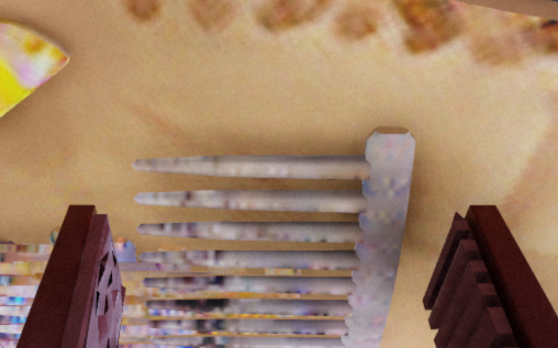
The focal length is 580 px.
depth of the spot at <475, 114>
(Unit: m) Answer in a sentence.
From the lens, the spot at <475, 114> is about 0.087 m away.
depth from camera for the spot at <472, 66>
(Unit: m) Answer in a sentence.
The camera is separated from the spot at <472, 66> by 0.082 m.
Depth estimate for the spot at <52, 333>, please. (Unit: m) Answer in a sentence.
The estimated depth of the spot at <52, 333> from the camera is 0.068 m.
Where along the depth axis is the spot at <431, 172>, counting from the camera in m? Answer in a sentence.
Relative to the camera, the spot at <431, 172> sits at a depth of 0.095 m.
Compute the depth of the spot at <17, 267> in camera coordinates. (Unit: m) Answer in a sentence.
The range from the camera to the spot at <17, 267> is 0.112 m.
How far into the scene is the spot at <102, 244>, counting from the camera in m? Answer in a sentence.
From where the picture was taken, the spot at <102, 244> is about 0.082 m away.
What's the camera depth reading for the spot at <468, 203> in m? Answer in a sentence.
Along the camera's viewing axis, the spot at <468, 203> is 0.098 m out.
